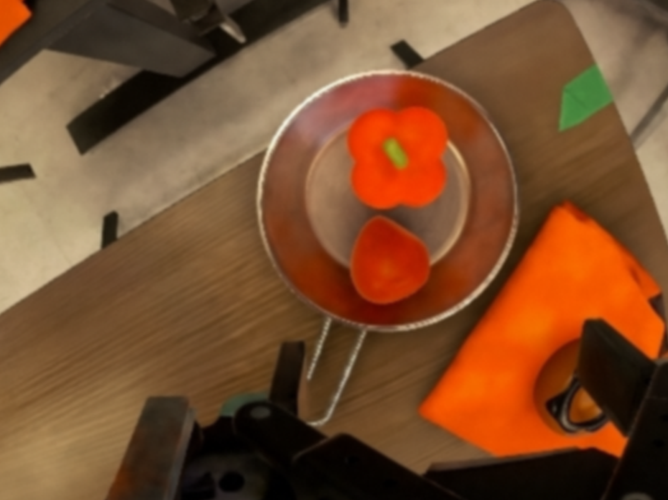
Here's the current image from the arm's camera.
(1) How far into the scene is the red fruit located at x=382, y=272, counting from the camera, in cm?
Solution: The red fruit located at x=382, y=272 sits about 25.6 centimeters away.
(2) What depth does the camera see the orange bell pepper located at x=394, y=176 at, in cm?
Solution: Somewhere near 22.6 centimeters.
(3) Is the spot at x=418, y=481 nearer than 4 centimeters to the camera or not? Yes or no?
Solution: No.
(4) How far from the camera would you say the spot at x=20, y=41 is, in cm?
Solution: The spot at x=20, y=41 sits about 26.0 centimeters away.
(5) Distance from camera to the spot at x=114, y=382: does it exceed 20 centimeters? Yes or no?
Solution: Yes.
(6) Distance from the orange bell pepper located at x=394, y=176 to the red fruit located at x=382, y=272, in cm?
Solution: Best guess: 5.2 centimeters.
